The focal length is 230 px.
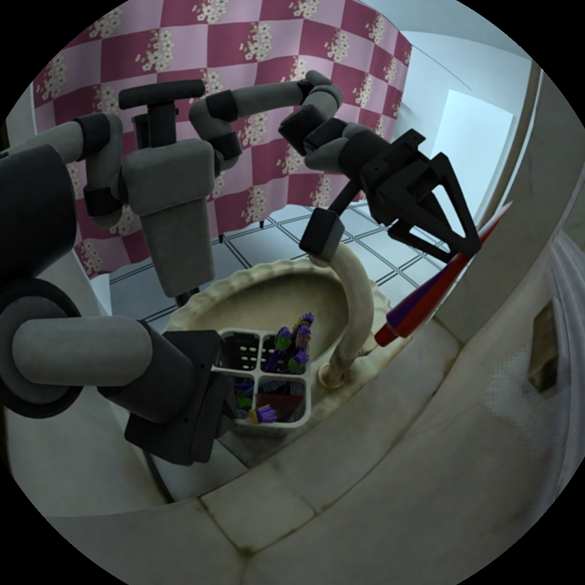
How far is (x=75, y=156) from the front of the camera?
0.716 ft

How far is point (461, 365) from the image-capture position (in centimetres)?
31.8

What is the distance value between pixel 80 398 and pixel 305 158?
0.954 meters

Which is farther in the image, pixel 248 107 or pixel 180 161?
pixel 248 107

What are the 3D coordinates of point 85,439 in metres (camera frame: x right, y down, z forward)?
(-0.639, 0.455, 0.402)

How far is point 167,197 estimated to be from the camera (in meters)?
0.397

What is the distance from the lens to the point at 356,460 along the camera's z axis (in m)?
0.257

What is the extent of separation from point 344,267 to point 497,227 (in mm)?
322

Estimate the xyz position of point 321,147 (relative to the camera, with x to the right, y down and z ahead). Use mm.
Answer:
(31, -155, 213)

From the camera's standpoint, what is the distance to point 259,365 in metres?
0.245

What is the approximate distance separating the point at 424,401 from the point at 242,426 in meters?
0.302

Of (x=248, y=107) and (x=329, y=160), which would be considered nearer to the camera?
(x=329, y=160)

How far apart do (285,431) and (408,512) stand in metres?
0.165

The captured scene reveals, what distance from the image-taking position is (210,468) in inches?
32.68

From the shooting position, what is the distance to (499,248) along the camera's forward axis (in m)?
0.296

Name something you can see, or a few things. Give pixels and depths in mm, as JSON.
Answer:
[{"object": "toothbrush", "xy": [302, 334], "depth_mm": 249}, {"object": "cream tap", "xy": [352, 267], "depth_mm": 245}]

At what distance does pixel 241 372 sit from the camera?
235 mm

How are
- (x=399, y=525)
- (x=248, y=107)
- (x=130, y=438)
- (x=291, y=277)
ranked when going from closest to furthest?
(x=399, y=525) → (x=130, y=438) → (x=248, y=107) → (x=291, y=277)
